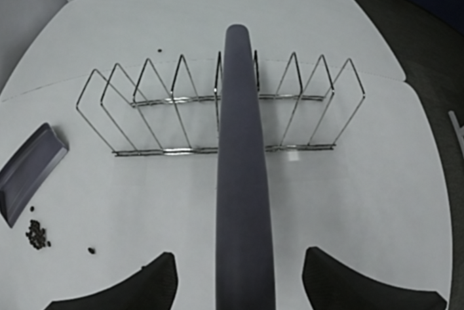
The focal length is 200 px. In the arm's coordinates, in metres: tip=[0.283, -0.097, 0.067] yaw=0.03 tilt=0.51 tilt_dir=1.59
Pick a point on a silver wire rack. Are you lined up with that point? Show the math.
Silver wire rack: at (176, 102)
Going straight down, the gripper lands at: (237, 248)
Error right in the image ≈ -0.089 m
Error up in the image ≈ 0.195 m
Image right, in the arm's axes = (cos(yaw), sin(yaw)) = (cos(0.03), sin(0.03)) = (1.000, 0.030)
Image up, in the arm's axes = (-sin(yaw), cos(yaw)) = (-0.030, 1.000)
Move = error right × image right + error up × image up = -0.089 × (1.000, 0.030) + 0.195 × (-0.030, 1.000) = (-0.095, 0.192) m
Target = tip + move = (0.283, -0.097) + (-0.095, 0.192) = (0.188, 0.095) m
Distance to move = √((-0.095)² + 0.192²) = 0.214 m
Lined up (within 0.02 m)? 0.214 ≥ 0.02, so no
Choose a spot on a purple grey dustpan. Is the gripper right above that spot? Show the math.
Purple grey dustpan: at (24, 178)
Going straight down, the gripper lands at: (237, 248)
Error right in the image ≈ -0.395 m
Error up in the image ≈ 0.063 m
Image right, in the arm's axes = (cos(yaw), sin(yaw)) = (cos(0.03), sin(0.03)) = (1.000, 0.030)
Image up, in the arm's axes = (-sin(yaw), cos(yaw)) = (-0.030, 1.000)
Move = error right × image right + error up × image up = -0.395 × (1.000, 0.030) + 0.063 × (-0.030, 1.000) = (-0.397, 0.051) m
Target = tip + move = (0.283, -0.097) + (-0.397, 0.051) = (-0.114, -0.046) m
Distance to move = √((-0.397)² + 0.051²) = 0.400 m
Lined up (within 0.02 m)? 0.400 ≥ 0.02, so no
